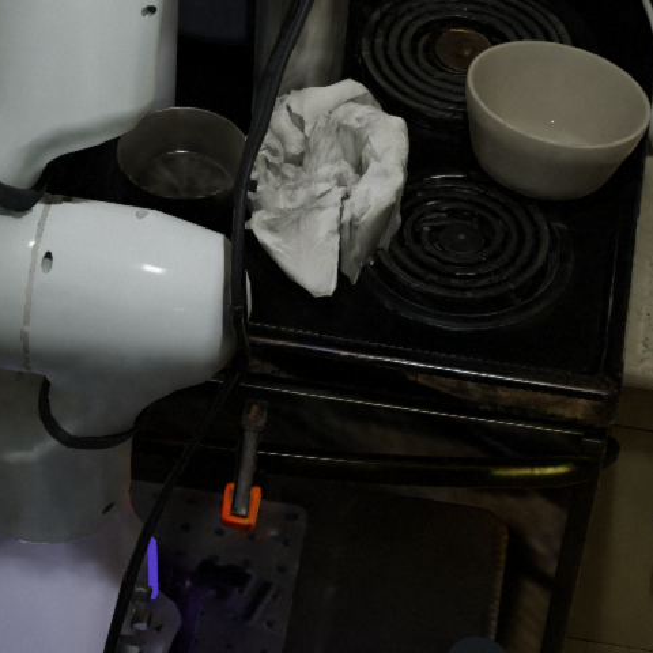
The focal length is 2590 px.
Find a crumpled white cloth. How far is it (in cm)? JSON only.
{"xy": [350, 146], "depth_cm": 210.1}
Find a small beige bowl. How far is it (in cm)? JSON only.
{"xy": [540, 134], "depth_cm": 221.5}
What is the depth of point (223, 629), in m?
1.883
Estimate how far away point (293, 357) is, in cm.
204.8
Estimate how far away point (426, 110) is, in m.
2.234
